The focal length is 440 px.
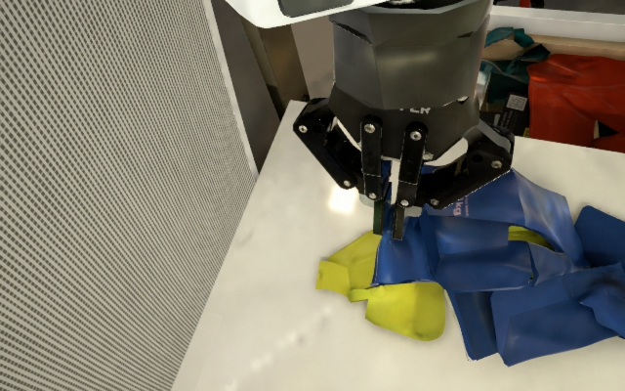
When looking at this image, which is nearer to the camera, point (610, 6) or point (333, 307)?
point (333, 307)

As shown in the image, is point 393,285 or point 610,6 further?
point 610,6

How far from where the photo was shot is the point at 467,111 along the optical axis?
224 millimetres

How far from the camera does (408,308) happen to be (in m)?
0.389

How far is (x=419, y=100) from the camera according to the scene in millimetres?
204

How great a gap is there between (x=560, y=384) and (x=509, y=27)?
50.4 cm

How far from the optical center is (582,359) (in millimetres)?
355

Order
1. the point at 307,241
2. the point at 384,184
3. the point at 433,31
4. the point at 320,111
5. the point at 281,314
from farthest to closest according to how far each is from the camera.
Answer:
the point at 307,241 → the point at 281,314 → the point at 384,184 → the point at 320,111 → the point at 433,31

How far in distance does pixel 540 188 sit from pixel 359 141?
179 millimetres

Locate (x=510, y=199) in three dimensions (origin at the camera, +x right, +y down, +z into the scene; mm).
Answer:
(139, 3, 307)

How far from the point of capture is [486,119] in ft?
2.123

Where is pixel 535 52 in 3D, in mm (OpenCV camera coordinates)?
(325, -208, 637)

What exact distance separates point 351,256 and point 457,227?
126mm

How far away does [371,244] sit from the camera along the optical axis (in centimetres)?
42.0

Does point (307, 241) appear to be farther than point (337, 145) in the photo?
Yes

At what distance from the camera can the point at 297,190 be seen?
0.468m

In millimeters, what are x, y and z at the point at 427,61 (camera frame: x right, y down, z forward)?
(50, -59, 192)

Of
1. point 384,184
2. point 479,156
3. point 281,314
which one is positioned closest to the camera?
point 479,156

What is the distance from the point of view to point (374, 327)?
1.289 feet

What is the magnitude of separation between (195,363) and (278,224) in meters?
0.153

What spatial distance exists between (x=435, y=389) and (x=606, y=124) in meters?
0.445

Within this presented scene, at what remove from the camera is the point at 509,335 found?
326mm

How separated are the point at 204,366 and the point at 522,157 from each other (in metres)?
0.369
